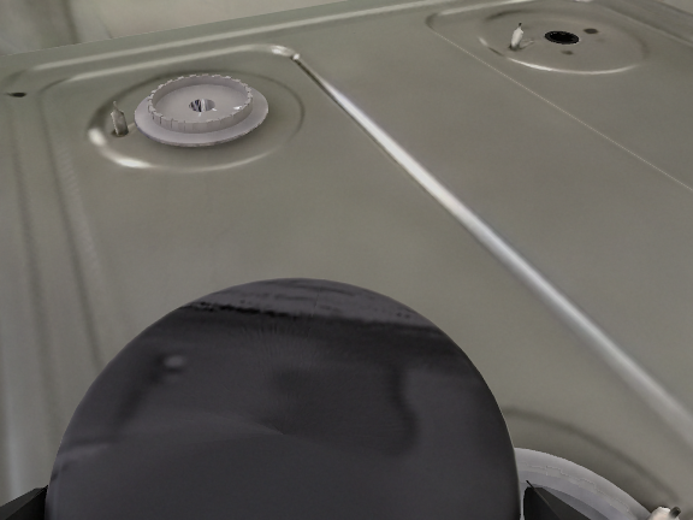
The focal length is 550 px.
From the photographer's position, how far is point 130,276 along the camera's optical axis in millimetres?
210

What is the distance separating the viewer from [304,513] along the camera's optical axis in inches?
2.92

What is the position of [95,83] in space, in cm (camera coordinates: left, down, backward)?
(14.8, -10.4, -32.2)

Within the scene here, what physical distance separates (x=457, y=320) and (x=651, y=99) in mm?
221

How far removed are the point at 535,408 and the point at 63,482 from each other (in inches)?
5.49

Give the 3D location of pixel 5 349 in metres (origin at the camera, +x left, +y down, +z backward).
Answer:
(0.110, 0.029, -0.174)

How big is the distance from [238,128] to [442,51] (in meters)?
0.15

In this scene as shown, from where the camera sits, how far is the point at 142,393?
0.09 meters

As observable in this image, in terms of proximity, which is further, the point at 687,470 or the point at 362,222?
the point at 362,222

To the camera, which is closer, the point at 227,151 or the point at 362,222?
the point at 362,222

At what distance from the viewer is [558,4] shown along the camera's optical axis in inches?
17.53

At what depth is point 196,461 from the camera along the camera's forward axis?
0.08 metres

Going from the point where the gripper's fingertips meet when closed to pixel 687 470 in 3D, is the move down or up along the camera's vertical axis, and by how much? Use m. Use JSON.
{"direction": "down", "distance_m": 0.023}

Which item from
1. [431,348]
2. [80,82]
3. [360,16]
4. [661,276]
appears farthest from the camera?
[360,16]

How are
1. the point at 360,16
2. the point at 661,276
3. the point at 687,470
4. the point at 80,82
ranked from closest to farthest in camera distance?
the point at 687,470 < the point at 661,276 < the point at 80,82 < the point at 360,16

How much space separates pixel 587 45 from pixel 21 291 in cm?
37.6

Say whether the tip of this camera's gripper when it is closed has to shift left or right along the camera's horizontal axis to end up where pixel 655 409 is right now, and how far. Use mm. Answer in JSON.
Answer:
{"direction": "right", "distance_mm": 104}

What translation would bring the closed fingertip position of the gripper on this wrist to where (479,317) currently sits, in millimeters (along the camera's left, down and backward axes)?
(-57, -16, -114)

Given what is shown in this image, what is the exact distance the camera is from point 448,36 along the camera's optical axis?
392 mm

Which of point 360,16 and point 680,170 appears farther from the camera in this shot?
point 360,16

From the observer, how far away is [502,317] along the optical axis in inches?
7.92

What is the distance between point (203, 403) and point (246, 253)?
0.457 feet

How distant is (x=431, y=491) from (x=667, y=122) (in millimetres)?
303

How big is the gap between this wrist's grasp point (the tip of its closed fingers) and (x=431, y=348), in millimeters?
33

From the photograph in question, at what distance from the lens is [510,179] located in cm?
25.7

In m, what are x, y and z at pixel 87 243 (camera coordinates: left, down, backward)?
(0.105, -0.007, -0.220)

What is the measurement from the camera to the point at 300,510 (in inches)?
2.92
